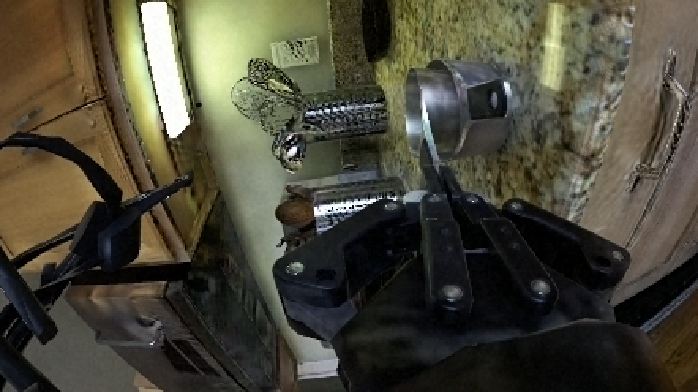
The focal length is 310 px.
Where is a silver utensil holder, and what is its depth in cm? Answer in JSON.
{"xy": [313, 133], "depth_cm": 63.2}
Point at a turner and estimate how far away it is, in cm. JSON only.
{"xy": [256, 67], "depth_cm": 57.8}
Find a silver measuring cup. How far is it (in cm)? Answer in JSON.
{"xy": [441, 136], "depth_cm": 21.0}
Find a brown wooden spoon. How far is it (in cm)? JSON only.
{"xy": [285, 212], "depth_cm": 62.6}
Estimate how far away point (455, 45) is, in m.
0.278
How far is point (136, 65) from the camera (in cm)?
43.1
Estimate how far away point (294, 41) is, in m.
0.653
